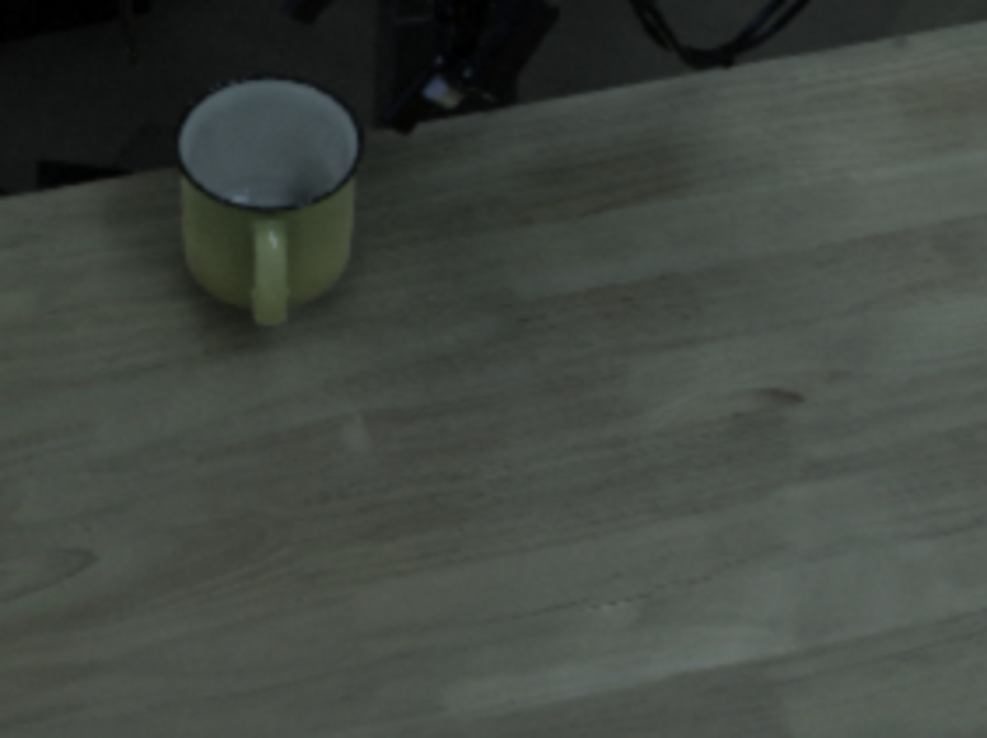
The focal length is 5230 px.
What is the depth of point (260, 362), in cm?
267.0
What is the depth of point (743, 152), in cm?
280.2
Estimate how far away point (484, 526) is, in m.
2.605
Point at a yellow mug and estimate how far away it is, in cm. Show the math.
Position in the image: (253, 141)
Opposite edges: (246, 307), (277, 76)
Size in pixels = √((277 − 246)² + (307 − 76)²) = 233 px
True size ≈ 12.0 cm
Distance from the camera = focal length × true size ÷ size in pixels = 5230 × 12.0 ÷ 233 = 269.4 cm
